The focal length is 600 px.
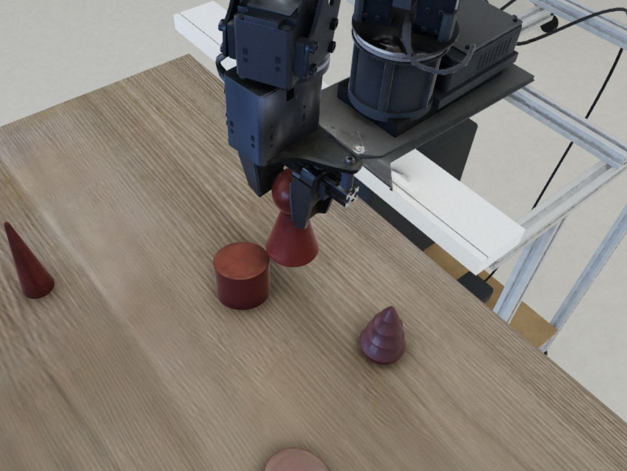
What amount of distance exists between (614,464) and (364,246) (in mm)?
237

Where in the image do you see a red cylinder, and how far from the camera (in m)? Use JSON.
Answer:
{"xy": [250, 287], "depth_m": 0.441}

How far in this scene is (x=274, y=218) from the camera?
525 millimetres

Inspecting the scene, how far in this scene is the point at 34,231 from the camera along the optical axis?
0.503 meters

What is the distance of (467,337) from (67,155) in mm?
398

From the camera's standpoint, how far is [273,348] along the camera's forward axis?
0.442 metres

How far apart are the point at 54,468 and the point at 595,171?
0.563 meters

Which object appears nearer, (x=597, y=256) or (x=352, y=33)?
(x=352, y=33)

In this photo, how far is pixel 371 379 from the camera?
43.0 cm

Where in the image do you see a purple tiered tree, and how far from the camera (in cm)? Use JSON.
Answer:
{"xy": [384, 337], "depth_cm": 42.0}

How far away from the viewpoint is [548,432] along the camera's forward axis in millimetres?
411

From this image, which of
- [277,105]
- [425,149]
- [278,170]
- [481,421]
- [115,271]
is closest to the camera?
[277,105]

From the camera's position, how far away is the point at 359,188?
936 mm

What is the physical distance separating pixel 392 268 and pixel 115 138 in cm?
30.1

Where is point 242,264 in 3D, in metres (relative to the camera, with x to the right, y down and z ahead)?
(-0.053, 0.021, 0.441)

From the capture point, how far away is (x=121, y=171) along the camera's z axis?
0.554m

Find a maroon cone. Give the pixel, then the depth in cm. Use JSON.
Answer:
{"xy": [39, 278], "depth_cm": 45.0}

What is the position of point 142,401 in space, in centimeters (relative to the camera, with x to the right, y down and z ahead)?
(-11.8, 11.4, 41.0)

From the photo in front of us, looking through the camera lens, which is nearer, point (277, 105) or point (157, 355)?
point (277, 105)

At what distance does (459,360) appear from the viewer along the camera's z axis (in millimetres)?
443
